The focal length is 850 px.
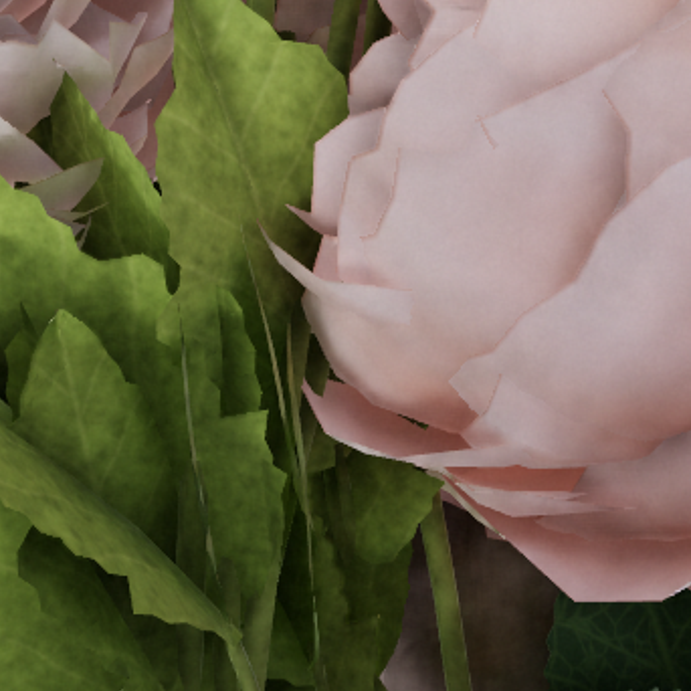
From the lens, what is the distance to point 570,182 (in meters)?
0.062

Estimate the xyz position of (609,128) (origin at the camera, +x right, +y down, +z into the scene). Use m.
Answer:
(0.018, -0.015, 0.061)

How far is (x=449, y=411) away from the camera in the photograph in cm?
8.2

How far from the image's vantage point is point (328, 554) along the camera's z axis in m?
0.091

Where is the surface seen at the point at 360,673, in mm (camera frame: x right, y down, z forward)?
(1, 35, 93)

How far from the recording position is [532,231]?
0.208 feet

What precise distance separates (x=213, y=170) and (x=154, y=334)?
0.015 metres

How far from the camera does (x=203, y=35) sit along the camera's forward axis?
0.070 metres

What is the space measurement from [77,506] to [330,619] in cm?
3.5

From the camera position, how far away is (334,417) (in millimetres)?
83

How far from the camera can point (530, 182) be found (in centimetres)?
6.3

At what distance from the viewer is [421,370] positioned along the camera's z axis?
7.7 centimetres

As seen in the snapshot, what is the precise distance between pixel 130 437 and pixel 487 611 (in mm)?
63

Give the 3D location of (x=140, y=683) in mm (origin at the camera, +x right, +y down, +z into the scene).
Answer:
(-18, 30, 74)

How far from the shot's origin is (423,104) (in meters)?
0.065
